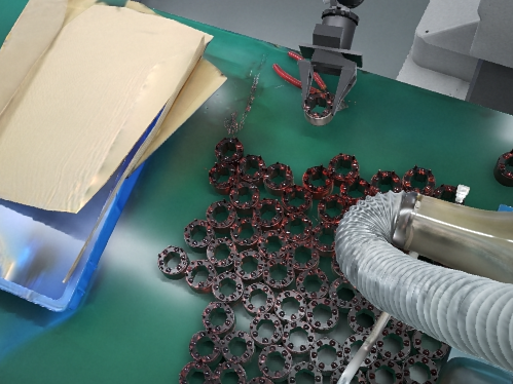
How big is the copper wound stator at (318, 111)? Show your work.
Physical size ≈ 5.6 cm
Endpoints: (318, 92), (318, 126)
Size in the image = 126 − 92 = 34 px
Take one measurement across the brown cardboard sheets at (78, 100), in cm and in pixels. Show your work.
Physical size ≈ 42.8 cm
Endpoints: (1, 198), (151, 9)
Size in the image = √((151 − 1)² + (198 − 9)²) = 241 px
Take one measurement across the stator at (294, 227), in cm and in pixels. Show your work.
Physical size ≈ 4.8 cm
Endpoints: (281, 230), (312, 224)
Size in the image = √((312 − 281)² + (230 − 224)²) = 32 px
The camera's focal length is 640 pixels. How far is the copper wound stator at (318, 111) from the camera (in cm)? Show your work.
Distance from the camera = focal length × physical size ÷ size in the image = 640 × 5.6 ÷ 34 = 105.4 cm
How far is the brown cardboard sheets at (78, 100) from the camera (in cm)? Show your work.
Distance from the camera = focal length × physical size ÷ size in the image = 640 × 42.8 ÷ 241 = 113.7 cm
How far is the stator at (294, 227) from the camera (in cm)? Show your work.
Distance from the camera = focal length × physical size ÷ size in the image = 640 × 4.8 ÷ 32 = 96.0 cm
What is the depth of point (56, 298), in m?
1.044
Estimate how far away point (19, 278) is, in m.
1.072
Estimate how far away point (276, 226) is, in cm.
101.8
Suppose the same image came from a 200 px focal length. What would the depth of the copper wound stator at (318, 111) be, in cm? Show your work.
Distance from the camera = focal length × physical size ÷ size in the image = 200 × 5.6 ÷ 34 = 32.9 cm
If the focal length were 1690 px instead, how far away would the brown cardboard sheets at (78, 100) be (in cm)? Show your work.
Distance from the camera = focal length × physical size ÷ size in the image = 1690 × 42.8 ÷ 241 = 300.1 cm
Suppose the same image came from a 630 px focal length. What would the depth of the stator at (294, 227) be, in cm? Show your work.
Distance from the camera = focal length × physical size ÷ size in the image = 630 × 4.8 ÷ 32 = 94.5 cm
